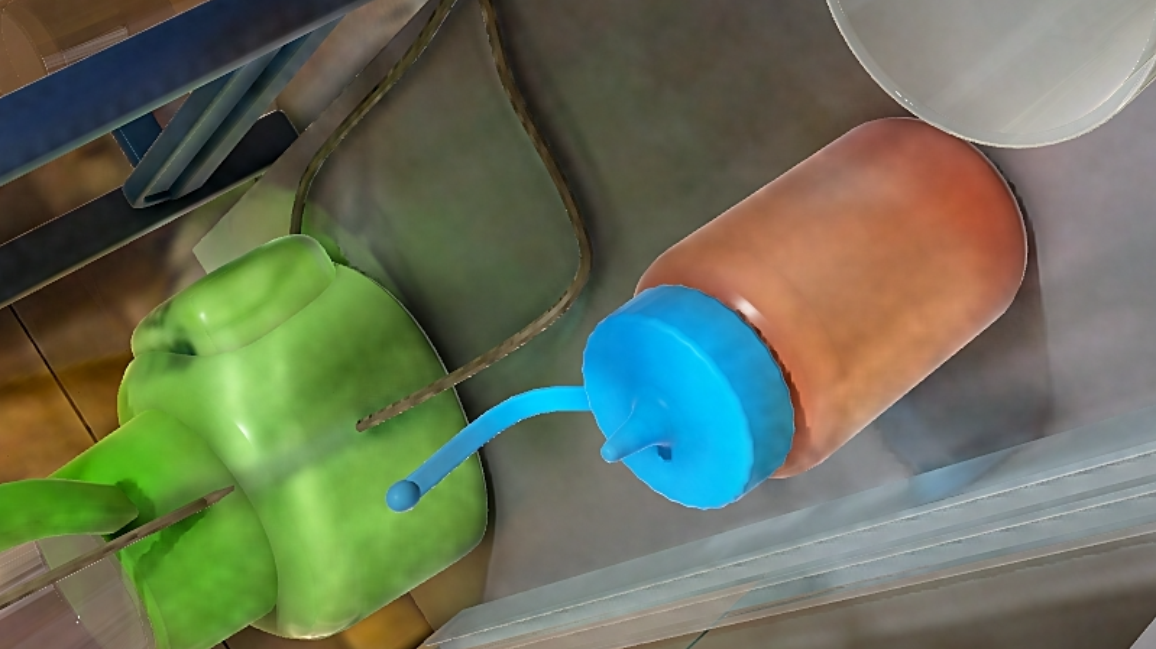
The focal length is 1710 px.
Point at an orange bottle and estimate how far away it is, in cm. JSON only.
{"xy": [915, 226], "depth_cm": 46.7}
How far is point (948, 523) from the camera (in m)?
0.534
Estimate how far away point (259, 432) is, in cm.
71.4
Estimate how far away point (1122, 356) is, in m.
0.491
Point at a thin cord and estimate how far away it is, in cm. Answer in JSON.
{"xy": [442, 6], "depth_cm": 63.7}
